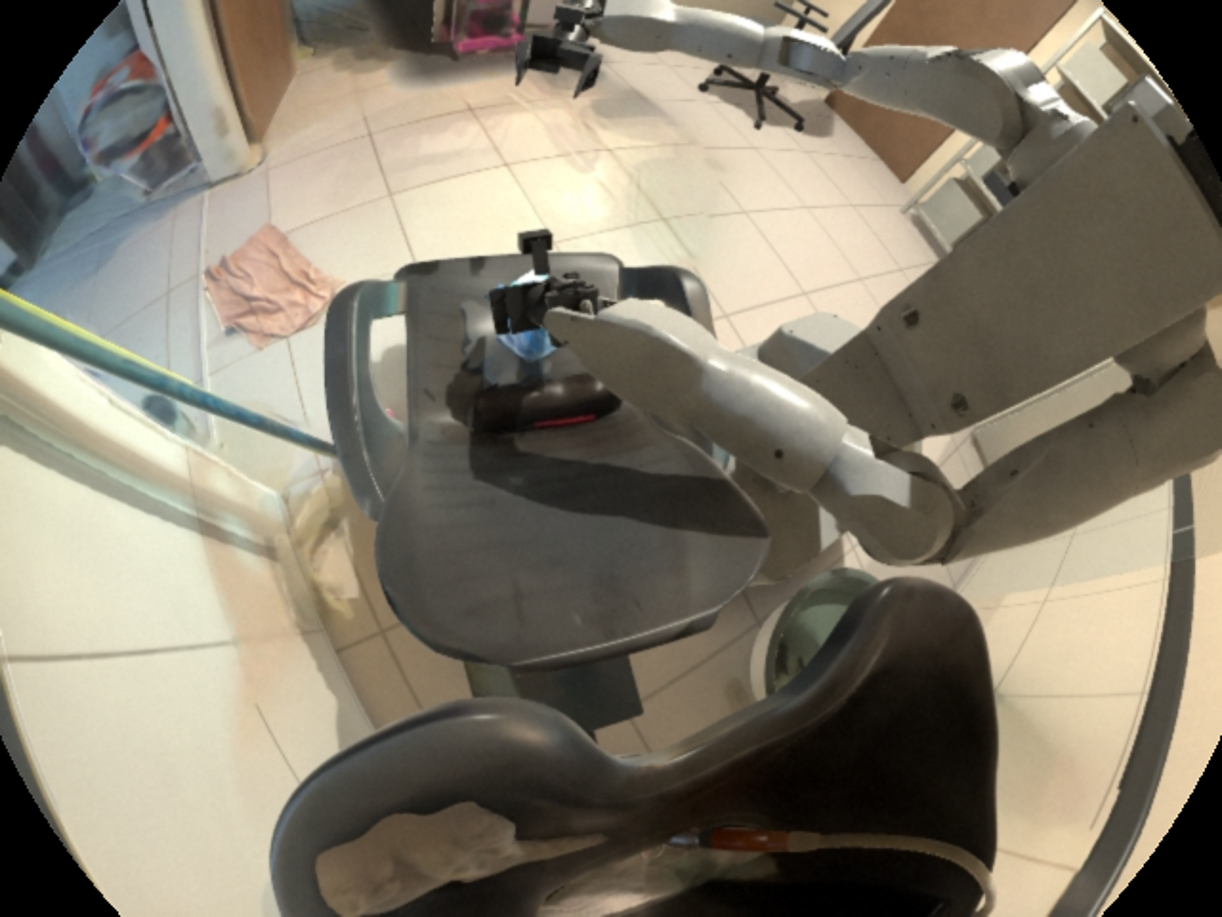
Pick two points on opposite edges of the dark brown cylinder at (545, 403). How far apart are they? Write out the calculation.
True span ≈ 7.5 cm
Edge pixels: (543, 380), (548, 427)
Span in pixels = √((548 - 543)² + (427 - 380)²) = 47 px
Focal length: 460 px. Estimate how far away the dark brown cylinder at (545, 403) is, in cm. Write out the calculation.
Depth = focal length × true span / span in pixels = 460 × 7.5 / 47 = 73.4 cm
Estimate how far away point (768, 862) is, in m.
0.411
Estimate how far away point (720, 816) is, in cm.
39.5
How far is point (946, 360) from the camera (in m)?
0.436
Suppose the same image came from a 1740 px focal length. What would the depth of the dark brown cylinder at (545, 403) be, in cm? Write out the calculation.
Depth = focal length × true span / span in pixels = 1740 × 7.5 / 47 = 277.7 cm
